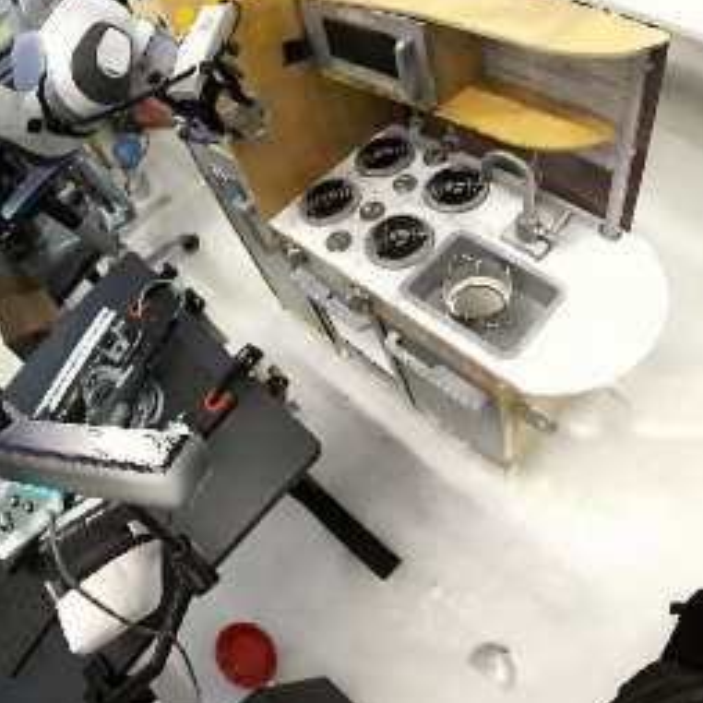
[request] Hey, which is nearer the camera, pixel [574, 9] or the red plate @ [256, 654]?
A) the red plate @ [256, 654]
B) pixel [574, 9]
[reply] B)
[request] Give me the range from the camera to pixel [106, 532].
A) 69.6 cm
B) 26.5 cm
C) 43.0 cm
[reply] A)
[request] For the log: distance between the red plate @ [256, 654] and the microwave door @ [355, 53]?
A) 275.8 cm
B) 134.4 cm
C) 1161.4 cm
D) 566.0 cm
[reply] B)
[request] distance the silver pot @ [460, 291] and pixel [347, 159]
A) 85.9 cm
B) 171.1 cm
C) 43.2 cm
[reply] C)
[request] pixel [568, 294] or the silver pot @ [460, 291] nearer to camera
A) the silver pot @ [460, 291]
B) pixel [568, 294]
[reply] B)
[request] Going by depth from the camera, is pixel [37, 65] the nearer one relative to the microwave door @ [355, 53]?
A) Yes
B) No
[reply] B)
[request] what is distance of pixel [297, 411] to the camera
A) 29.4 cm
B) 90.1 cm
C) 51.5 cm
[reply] B)
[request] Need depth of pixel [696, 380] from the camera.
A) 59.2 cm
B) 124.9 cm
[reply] B)
